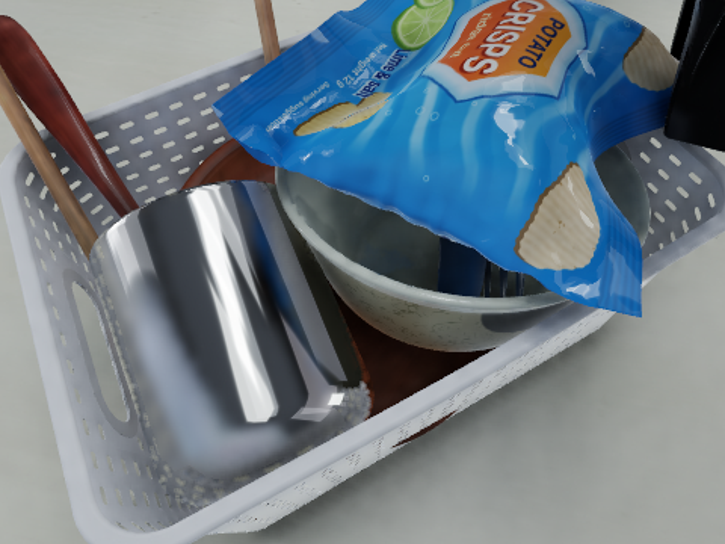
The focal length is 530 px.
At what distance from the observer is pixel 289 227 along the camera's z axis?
6.52 inches

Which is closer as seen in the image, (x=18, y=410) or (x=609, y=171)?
(x=609, y=171)

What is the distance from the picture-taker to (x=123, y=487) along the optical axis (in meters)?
0.151

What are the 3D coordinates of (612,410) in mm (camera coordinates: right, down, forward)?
(106, 58, 225)

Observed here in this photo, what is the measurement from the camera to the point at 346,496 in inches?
8.41

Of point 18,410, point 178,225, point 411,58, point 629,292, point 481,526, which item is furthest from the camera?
point 18,410

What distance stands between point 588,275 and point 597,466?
122mm

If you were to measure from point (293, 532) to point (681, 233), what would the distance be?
183mm

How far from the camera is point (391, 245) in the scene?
0.223 metres

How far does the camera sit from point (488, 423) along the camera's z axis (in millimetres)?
225

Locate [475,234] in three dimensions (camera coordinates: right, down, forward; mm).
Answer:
(29, -10, 137)

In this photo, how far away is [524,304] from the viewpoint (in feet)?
0.454

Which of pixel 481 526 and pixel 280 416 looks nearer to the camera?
pixel 280 416

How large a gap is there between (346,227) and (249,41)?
19.8 centimetres

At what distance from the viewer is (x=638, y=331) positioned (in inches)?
9.51

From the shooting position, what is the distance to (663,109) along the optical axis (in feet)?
0.540

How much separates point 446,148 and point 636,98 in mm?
75
